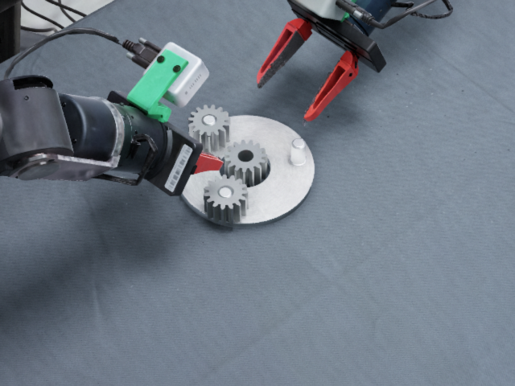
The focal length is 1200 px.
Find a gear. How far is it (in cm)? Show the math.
Location: (229, 211)
Opposite edges: (226, 174), (226, 223)
Apparent size = 223 - 174 = 49 px
Actual size ≈ 4.6 cm
Distance from the camera = focal length * actual size / apparent size = 1200 * 4.6 / 49 = 112.7 cm
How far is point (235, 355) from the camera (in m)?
1.059
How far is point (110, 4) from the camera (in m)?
1.336
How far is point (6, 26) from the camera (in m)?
1.724
